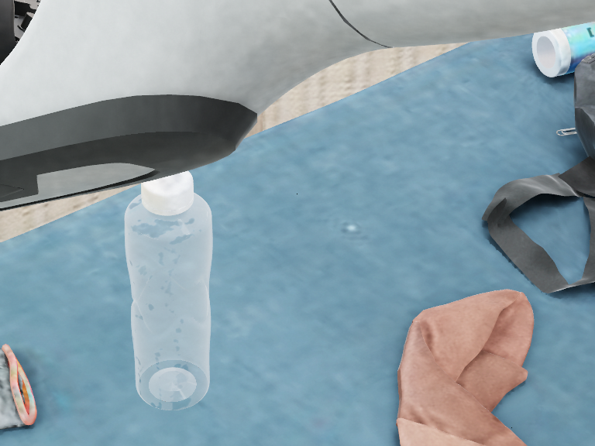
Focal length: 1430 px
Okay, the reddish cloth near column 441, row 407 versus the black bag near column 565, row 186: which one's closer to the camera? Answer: the reddish cloth
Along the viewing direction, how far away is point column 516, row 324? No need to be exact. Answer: 41 inches
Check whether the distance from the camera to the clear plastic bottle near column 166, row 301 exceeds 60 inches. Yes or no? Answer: no
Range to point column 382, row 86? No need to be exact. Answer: 51 inches
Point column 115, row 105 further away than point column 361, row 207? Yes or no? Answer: no
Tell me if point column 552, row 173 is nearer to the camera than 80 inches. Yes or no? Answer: yes
